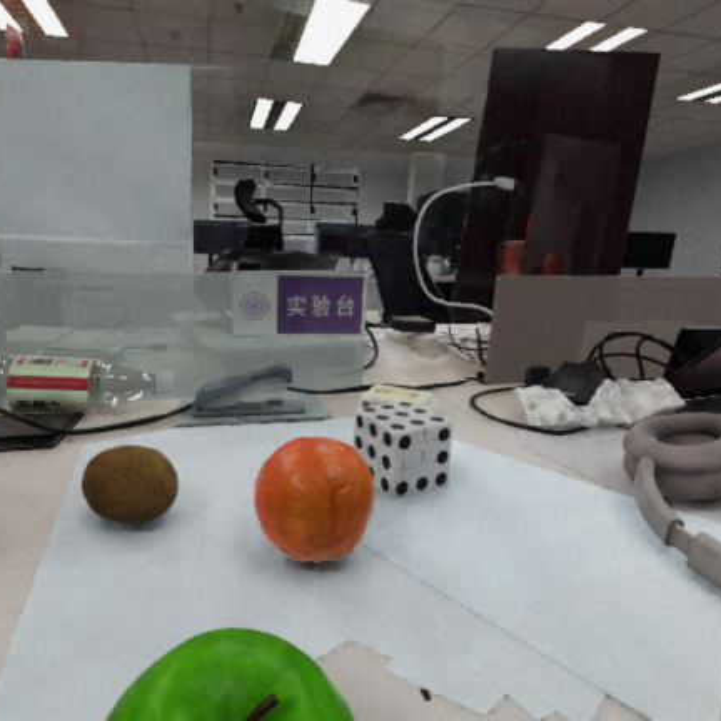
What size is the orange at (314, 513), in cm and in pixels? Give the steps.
Physical span ~ 7.3 cm
Edge pixels: (314, 437), (314, 562)
Span in pixels = 562 - 437 = 125 px
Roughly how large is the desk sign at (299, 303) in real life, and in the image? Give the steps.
Physical span ~ 17.8 cm
Edge pixels: (232, 303), (363, 303)
Span in pixels = 363 - 232 = 131 px
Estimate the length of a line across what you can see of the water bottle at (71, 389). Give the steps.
Physical span ~ 6.4 cm
Edge pixels: (70, 411), (73, 357)
Span in pixels = sqrt((73 - 70)**2 + (411 - 357)**2) = 54 px
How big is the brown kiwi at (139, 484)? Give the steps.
Physical span ~ 6.6 cm
Edge pixels: (82, 484), (178, 484)
Span in pixels = 178 - 82 = 96 px
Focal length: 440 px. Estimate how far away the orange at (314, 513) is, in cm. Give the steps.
Depth = focal length * physical span / span in pixels = 440 * 7.3 / 125 = 25.7 cm
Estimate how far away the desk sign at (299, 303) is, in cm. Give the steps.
Depth = focal length * physical span / span in pixels = 440 * 17.8 / 131 = 59.8 cm
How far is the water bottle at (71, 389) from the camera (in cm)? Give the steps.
Depth = focal length * physical span / span in pixels = 440 * 6.4 / 54 = 52.1 cm
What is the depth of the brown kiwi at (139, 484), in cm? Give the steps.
Depth = focal length * physical span / span in pixels = 440 * 6.6 / 96 = 30.2 cm
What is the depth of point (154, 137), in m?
0.633
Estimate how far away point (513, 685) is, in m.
0.200
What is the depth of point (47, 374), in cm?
49.2
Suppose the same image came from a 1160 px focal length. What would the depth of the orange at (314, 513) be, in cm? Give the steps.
Depth = focal length * physical span / span in pixels = 1160 * 7.3 / 125 = 67.7 cm
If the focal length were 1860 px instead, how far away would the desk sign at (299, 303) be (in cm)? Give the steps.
Depth = focal length * physical span / span in pixels = 1860 * 17.8 / 131 = 252.7 cm
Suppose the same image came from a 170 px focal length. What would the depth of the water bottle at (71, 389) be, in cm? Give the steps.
Depth = focal length * physical span / span in pixels = 170 * 6.4 / 54 = 20.1 cm
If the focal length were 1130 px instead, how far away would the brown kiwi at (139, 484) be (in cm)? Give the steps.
Depth = focal length * physical span / span in pixels = 1130 * 6.6 / 96 = 77.7 cm
